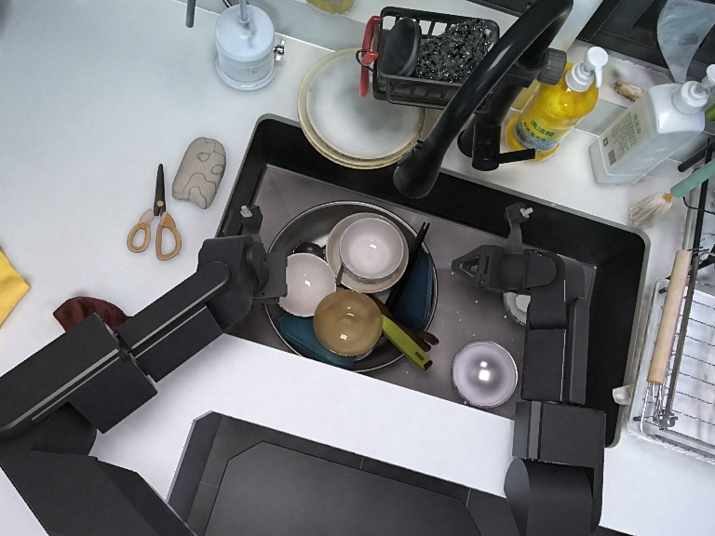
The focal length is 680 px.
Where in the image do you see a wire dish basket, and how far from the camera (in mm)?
(688, 371), 1061 mm

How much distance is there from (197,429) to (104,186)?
1.607 feet

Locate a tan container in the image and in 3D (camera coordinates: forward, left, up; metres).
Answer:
[345,323], at (1.178, 0.020, -0.097)

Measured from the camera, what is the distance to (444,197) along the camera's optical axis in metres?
1.227

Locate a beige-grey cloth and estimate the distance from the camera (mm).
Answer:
(202, 185), 1040 mm

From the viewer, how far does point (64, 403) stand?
731 mm

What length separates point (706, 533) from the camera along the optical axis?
101.8cm

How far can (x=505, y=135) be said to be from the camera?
45.51 inches

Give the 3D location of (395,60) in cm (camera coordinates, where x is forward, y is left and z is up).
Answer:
(88.3, -4.9, 27.2)

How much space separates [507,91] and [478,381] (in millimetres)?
530

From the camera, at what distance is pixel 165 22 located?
3.718 feet

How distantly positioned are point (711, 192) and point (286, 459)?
1032mm

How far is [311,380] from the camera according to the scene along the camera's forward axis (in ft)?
3.301

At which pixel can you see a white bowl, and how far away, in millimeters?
(374, 257), 1236 millimeters

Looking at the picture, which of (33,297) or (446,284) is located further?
(446,284)

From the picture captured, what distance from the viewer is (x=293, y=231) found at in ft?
3.960

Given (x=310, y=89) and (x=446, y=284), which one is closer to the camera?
(x=310, y=89)

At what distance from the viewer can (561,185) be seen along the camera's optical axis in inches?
45.04

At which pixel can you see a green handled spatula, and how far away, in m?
[395, 334], 1.156 m

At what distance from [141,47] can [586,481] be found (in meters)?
0.949

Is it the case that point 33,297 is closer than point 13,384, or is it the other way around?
point 13,384

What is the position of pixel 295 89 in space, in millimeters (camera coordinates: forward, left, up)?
(1130, 103, 298)
